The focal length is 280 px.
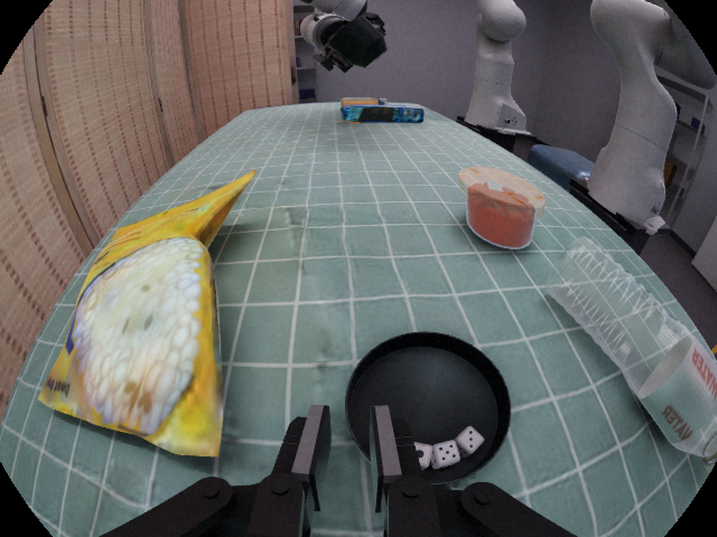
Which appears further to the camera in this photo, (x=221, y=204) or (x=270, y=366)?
(x=221, y=204)

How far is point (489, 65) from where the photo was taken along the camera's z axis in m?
0.568

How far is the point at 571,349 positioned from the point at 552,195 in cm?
30.4

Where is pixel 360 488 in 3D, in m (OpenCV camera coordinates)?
(0.001, 0.101, 0.101)

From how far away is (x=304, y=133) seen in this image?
0.552 metres

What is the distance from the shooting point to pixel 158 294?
0.397ft

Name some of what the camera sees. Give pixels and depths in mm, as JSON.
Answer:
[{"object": "clear water bottle", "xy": [610, 314], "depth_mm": 127}, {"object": "clear plastic tub", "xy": [508, 227], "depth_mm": 218}, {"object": "blue food package", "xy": [372, 113], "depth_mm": 615}, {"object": "yellow snack bag", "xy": [158, 379], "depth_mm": 100}, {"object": "white die", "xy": [448, 451], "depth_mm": 101}]

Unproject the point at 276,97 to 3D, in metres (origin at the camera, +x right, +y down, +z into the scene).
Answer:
(-0.347, -0.720, 0.997)

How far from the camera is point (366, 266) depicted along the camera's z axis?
0.219 meters

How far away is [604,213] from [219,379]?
0.540m

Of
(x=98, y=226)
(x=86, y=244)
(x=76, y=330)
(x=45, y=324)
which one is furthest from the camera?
(x=98, y=226)

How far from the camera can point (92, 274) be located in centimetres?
14.4

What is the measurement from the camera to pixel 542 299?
0.191m

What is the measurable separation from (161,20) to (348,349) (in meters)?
1.089

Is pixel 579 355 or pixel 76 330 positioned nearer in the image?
pixel 76 330

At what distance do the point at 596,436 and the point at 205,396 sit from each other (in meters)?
0.214

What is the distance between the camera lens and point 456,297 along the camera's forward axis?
7.66 inches

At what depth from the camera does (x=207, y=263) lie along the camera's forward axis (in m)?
0.145
